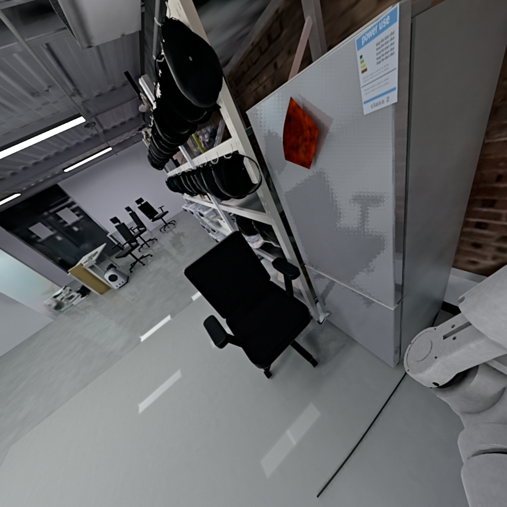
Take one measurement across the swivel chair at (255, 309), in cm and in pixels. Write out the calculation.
True span ≈ 79.2 cm
Edge pixels: (228, 235), (275, 360)
Span in the image = √((275 − 228)² + (360 − 235)²) = 134 px
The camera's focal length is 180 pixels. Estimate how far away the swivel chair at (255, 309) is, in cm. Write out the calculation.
Depth = focal length × true span / span in the image = 180 × 79.2 / 134 = 106.4 cm
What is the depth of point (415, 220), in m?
0.578
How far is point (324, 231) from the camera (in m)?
0.787
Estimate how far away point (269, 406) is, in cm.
122.9
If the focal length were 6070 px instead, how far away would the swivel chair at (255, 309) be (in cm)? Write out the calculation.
Depth = focal length × true span / span in the image = 6070 × 79.2 / 134 = 3587.6 cm
